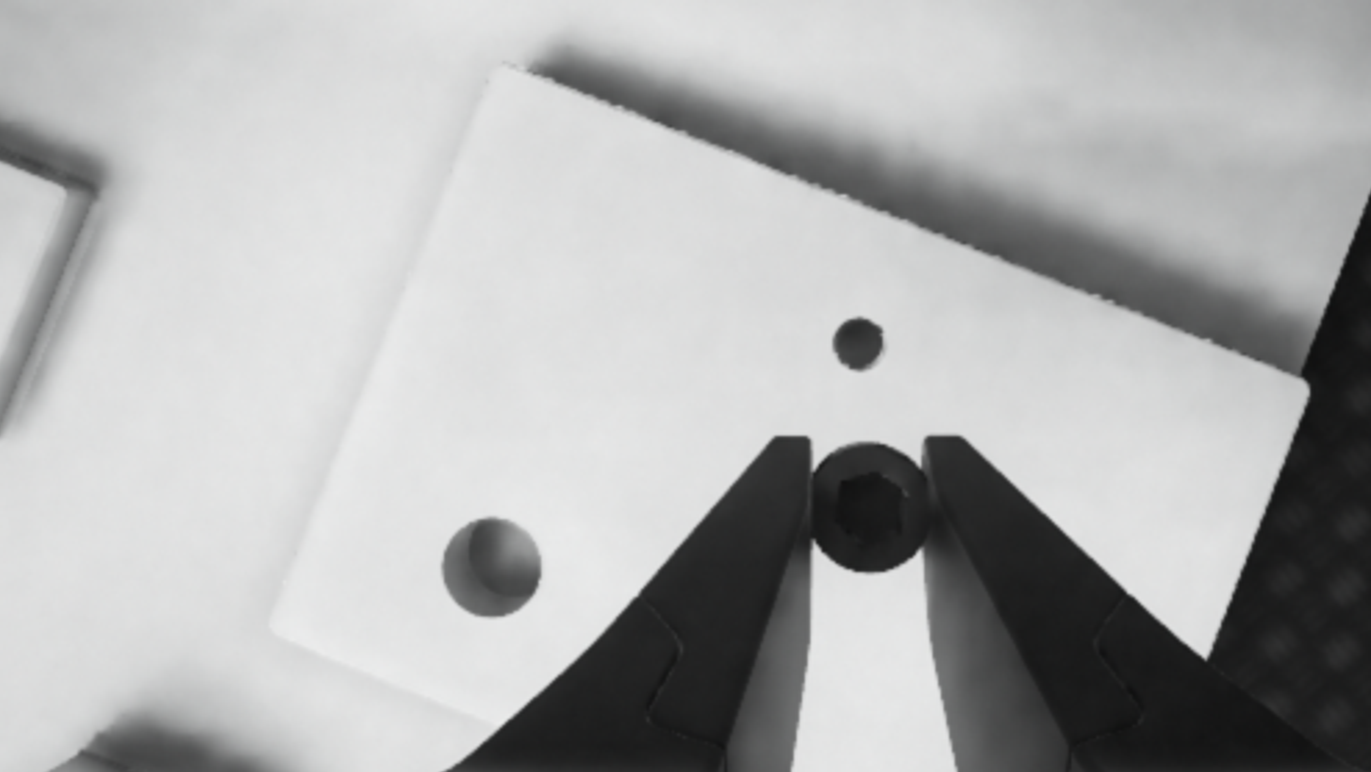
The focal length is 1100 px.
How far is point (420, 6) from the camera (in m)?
0.203
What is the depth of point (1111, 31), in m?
0.202
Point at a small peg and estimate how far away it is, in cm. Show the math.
Pixel: (889, 517)
Opposite edges: (870, 442), (870, 574)
Apparent size = 574 - 442 = 132 px
True size ≈ 1.3 cm
Depth = focal length · true size / apparent size = 1100 · 1.3 / 132 = 10.8 cm
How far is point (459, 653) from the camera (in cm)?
18.7
